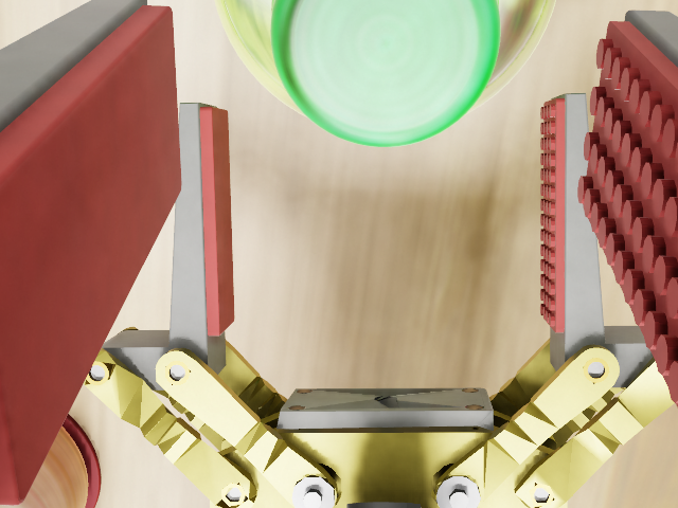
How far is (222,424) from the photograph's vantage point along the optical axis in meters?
0.23

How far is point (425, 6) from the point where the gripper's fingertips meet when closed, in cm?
2.0

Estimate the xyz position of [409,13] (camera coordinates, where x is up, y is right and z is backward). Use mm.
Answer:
(30, 9, -120)

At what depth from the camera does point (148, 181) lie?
0.10 meters

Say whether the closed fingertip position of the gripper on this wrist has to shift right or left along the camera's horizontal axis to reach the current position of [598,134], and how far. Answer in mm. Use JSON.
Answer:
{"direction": "right", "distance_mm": 23}

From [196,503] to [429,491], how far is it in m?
0.20

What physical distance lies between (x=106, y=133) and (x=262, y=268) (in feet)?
0.93

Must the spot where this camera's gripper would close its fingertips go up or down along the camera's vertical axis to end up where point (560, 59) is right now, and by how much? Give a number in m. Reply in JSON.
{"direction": "up", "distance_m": 0.049}

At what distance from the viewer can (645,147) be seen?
3.40 inches

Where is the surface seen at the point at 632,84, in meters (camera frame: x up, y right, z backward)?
(0.015, 0.027, -0.088)

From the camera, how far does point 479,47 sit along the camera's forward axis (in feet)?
0.40

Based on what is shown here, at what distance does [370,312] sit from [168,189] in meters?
0.27

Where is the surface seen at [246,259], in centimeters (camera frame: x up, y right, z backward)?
(-0.2, -3.4, -36.0)

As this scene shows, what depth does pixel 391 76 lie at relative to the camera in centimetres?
12.4

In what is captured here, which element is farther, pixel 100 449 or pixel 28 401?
pixel 100 449

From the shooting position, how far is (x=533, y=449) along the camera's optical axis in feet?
0.75

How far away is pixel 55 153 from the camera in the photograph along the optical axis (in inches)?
2.64

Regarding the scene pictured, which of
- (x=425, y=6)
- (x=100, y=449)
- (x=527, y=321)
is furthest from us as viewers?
(x=100, y=449)

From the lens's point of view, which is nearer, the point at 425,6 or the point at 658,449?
the point at 425,6

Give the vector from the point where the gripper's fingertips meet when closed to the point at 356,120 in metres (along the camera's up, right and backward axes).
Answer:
(0.001, -0.002, -0.019)

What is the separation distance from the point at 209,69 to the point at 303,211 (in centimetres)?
6.1

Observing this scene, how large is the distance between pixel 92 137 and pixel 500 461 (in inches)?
6.93

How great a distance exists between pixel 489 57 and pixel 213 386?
5.28 inches

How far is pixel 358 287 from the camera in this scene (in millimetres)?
363

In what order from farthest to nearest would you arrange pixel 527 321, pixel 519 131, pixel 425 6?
pixel 527 321, pixel 519 131, pixel 425 6

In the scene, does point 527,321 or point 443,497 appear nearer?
point 443,497

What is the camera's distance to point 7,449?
0.06 meters
